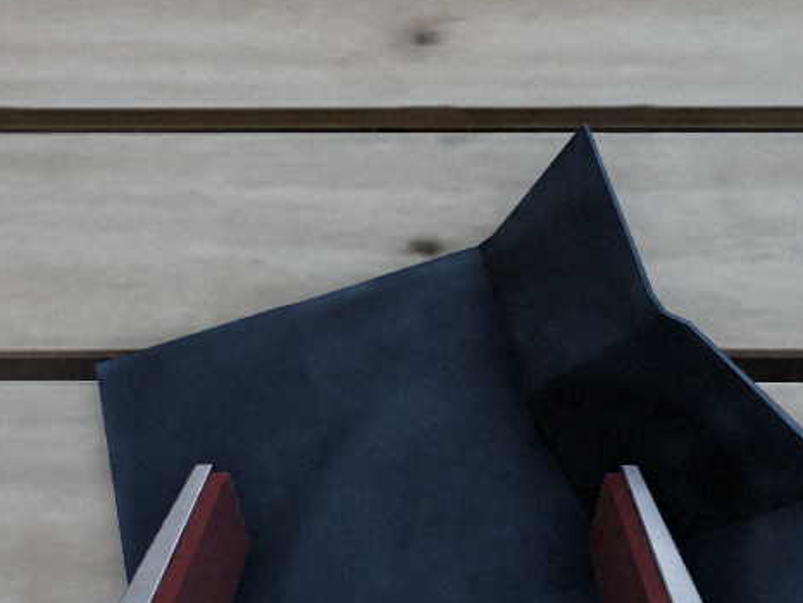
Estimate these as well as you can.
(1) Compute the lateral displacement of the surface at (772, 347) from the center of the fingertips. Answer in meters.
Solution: About 0.085 m right.
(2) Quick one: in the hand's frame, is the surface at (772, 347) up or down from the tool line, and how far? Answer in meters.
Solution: Target offset 0.014 m up.
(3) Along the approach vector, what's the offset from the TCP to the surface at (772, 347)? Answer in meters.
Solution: Still 0.034 m.
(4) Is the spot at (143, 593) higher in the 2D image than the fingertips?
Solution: No.
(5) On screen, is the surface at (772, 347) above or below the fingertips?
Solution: In the camera image, the surface at (772, 347) is above the fingertips.
